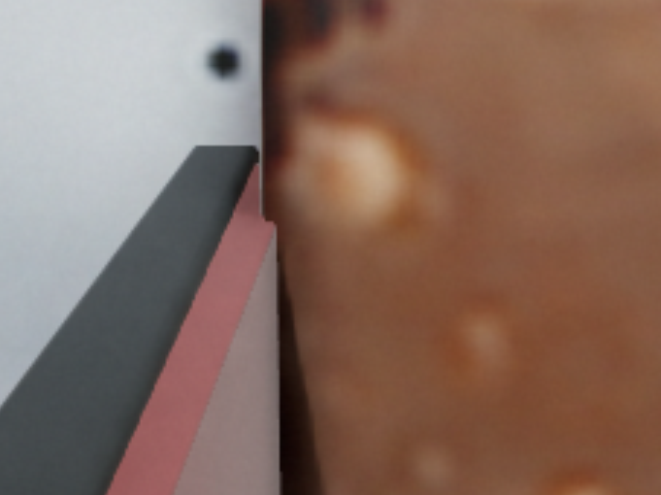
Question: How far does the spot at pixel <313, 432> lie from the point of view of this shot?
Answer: It's 12.4 centimetres away.

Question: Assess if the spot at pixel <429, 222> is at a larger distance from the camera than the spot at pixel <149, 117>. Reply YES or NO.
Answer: NO

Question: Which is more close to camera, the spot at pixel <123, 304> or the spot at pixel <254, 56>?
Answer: That would be the spot at pixel <123, 304>.

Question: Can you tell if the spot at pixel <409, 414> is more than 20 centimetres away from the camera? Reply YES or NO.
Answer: NO

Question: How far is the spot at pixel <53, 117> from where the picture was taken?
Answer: 18.8 centimetres, roughly.

